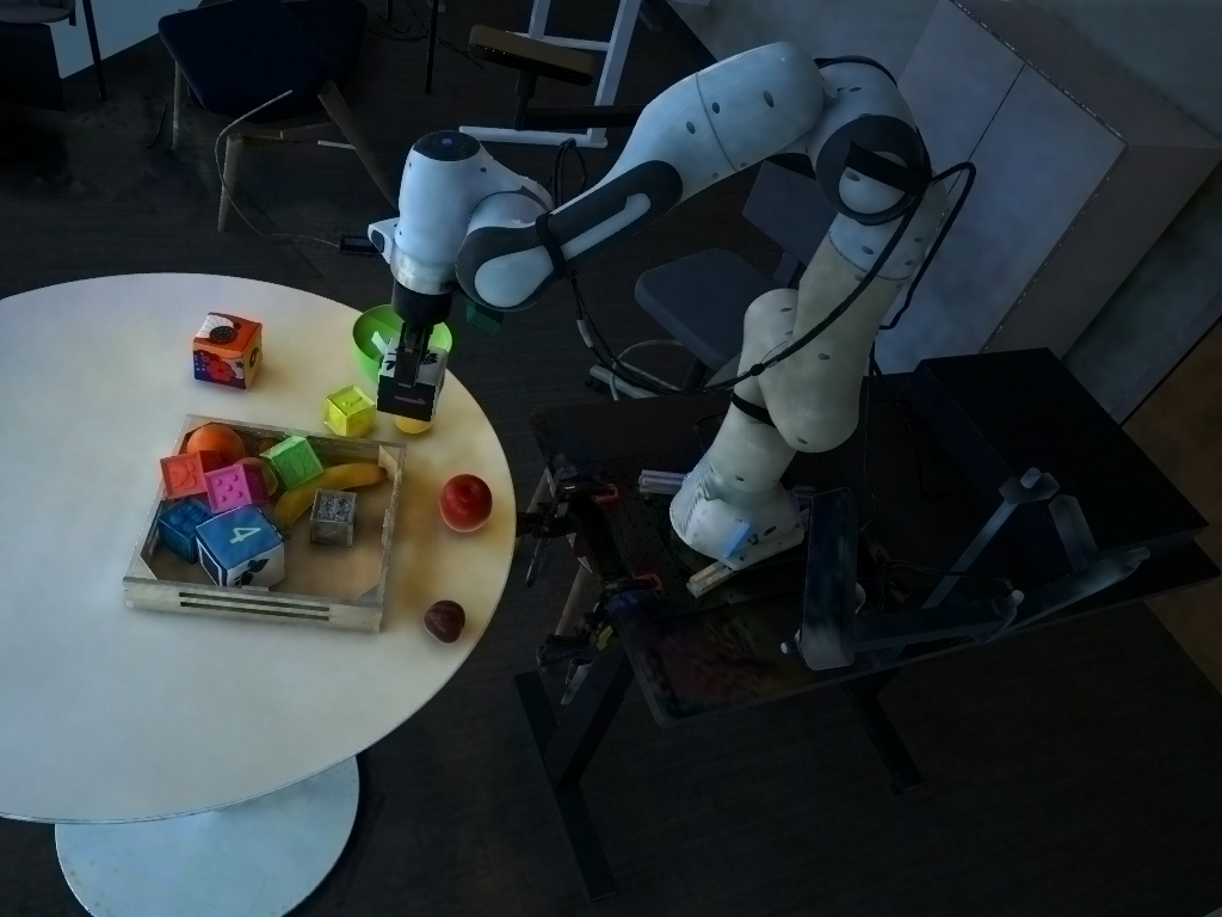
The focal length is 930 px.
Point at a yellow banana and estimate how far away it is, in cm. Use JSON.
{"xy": [368, 477], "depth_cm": 131.4}
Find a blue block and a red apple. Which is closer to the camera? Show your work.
Blue block: at (242, 537), depth: about 113.4 cm
Red apple: at (470, 503), depth: about 127.6 cm
Depths: 113.4 < 127.6
Answer: blue block
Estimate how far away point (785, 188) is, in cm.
262.5
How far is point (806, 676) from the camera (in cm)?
135.9
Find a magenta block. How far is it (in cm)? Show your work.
Location: (251, 484)
Edges: (207, 495), (264, 481)
Size in pixels = sqrt((264 - 207)^2 + (495 - 481)^2) = 59 px
Real size: about 7.4 cm
Depth = focal length * real size / size in pixels = 930 * 7.4 / 59 = 116.6 cm
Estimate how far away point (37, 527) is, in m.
1.166
